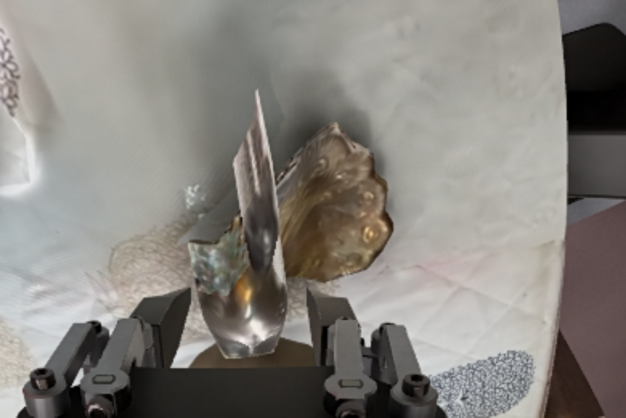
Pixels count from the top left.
Input: What's the approach-axis offset to the surface at column 318, row 196 from the fingertips? (Unit: meters)
Output: around 0.010m
Input: The gripper should point straight at the surface at column 318, row 196. How far must it move in each in-plane direction? (Unit: meters)
Output: 0.031m right, 0.041m up
